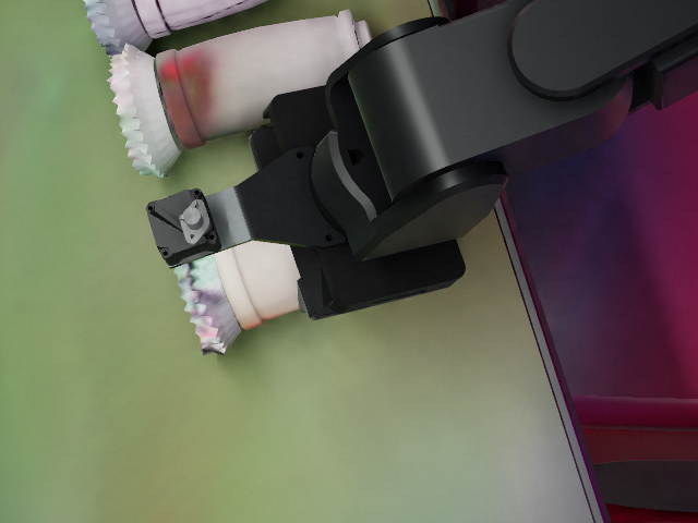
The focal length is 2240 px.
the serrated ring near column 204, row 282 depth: 1059 mm.
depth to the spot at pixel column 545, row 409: 1073 mm.
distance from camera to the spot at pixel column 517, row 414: 1075 mm.
